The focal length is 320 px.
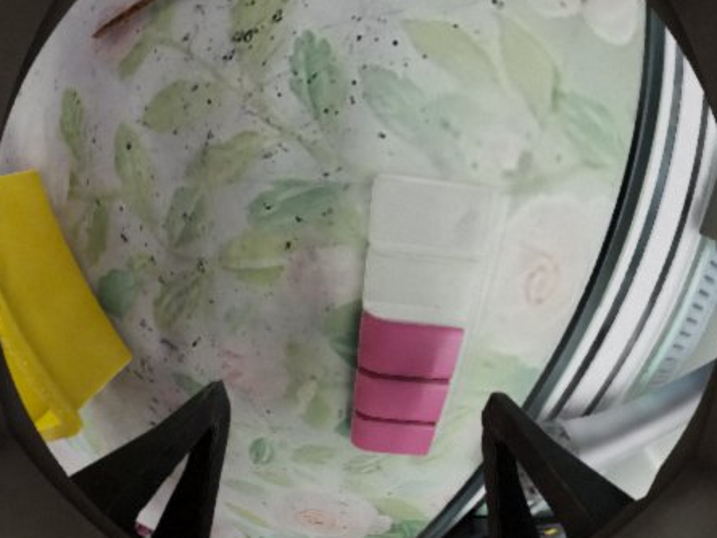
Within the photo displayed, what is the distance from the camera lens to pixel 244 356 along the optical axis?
0.17m

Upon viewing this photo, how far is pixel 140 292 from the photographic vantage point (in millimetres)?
161

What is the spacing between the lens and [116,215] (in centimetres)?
14.6

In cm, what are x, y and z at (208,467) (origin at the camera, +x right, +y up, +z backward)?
(-4.8, -6.2, -8.0)

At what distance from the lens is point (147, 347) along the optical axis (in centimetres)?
17.5

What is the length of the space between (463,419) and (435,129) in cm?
15.7

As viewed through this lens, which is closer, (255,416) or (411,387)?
(411,387)

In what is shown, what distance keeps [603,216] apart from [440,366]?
0.11m

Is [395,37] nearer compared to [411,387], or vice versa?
[395,37]

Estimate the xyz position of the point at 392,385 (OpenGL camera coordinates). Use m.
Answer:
(0.016, -0.054, -0.142)

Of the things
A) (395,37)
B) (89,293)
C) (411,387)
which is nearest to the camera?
(395,37)

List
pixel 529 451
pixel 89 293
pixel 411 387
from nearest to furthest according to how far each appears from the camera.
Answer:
pixel 529 451 → pixel 411 387 → pixel 89 293

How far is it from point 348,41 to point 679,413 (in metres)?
0.28

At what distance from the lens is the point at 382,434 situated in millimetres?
154

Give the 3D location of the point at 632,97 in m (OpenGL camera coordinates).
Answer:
(0.133, 0.086, -0.101)

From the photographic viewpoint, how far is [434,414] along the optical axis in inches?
5.77

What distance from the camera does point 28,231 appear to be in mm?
127

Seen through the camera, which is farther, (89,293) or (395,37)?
(89,293)

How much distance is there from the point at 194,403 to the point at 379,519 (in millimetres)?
234

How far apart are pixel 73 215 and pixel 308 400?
0.637ft

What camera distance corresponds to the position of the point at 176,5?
4.17 inches

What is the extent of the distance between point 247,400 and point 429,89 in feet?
0.63

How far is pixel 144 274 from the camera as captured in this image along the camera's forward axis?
15.7 cm
